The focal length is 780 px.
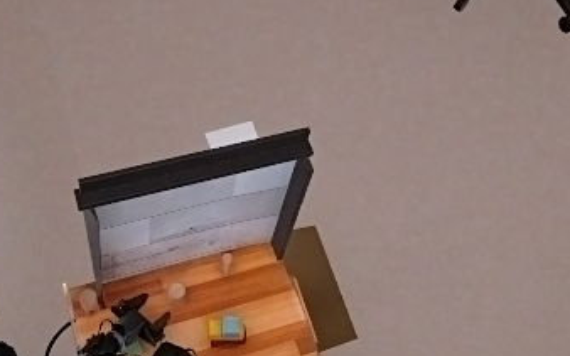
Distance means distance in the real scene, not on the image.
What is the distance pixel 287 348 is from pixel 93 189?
1.668 feet

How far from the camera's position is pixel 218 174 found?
3.765 ft

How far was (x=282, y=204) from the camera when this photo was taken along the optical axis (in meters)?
1.367

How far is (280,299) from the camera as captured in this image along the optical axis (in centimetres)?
145.6

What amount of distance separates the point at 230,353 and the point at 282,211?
0.269 meters

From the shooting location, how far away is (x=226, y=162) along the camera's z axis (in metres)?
1.159

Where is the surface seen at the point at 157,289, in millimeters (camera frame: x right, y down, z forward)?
(-233, 203, 1431)

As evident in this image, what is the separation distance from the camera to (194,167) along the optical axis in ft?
3.752

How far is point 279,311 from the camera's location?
144.5cm

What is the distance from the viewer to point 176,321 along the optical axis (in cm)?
140.8

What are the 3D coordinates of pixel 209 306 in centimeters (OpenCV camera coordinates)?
(-13.7, 23.3, 143.0)

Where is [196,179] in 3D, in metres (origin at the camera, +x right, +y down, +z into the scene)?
(-0.130, 0.002, 1.138)

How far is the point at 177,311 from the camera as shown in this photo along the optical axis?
1417 millimetres

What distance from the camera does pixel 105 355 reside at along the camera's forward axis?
1.167 metres
